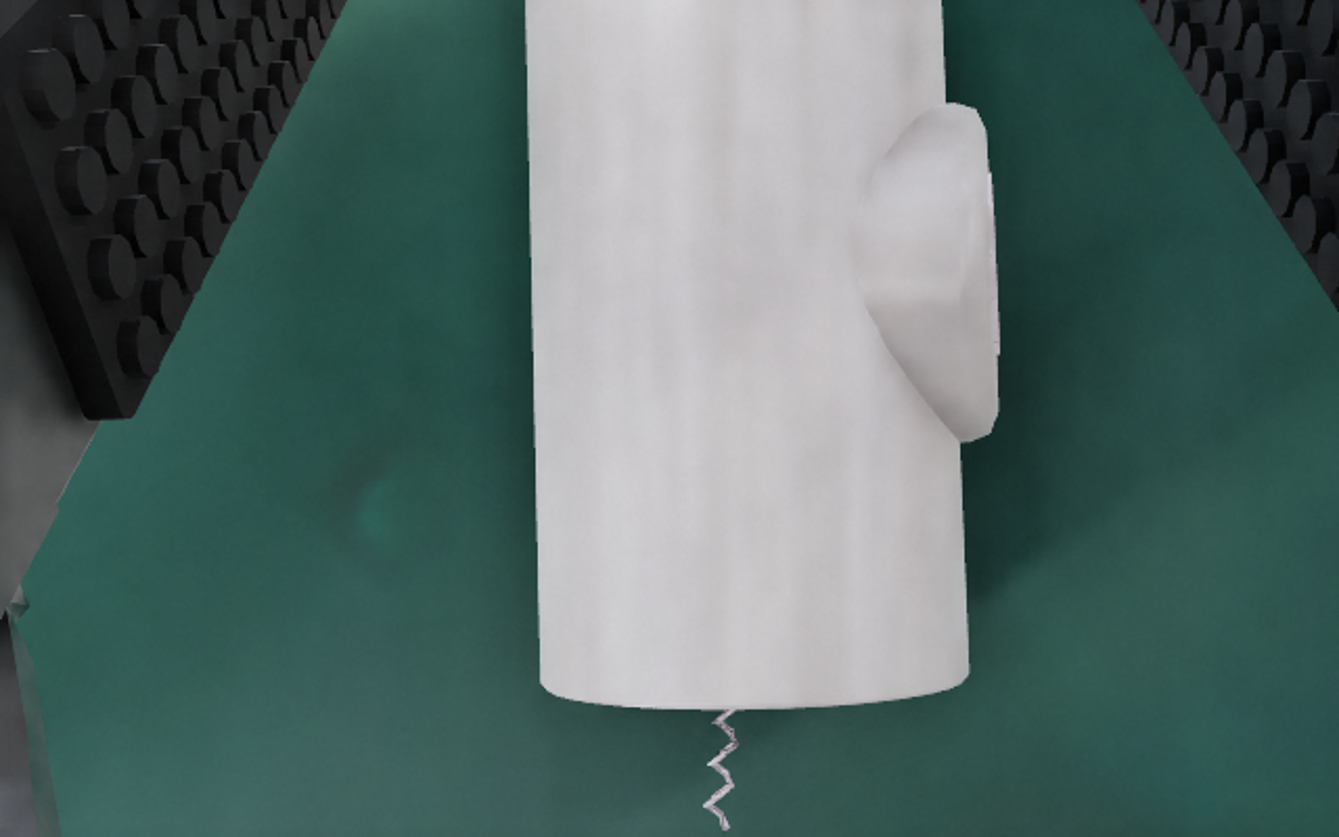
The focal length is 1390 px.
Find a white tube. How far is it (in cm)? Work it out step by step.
Position in the image: (678, 400)
Endpoints: (535, 417), (997, 407)
Apparent size = √((997 − 535)² + (417 − 407)²) = 462 px
True size ≈ 4.6 cm
Depth = focal length × true size ÷ apparent size = 1390 × 4.6 ÷ 462 = 13.8 cm
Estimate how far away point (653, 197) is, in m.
0.131
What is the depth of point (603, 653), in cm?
13.2
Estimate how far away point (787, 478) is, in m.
0.127
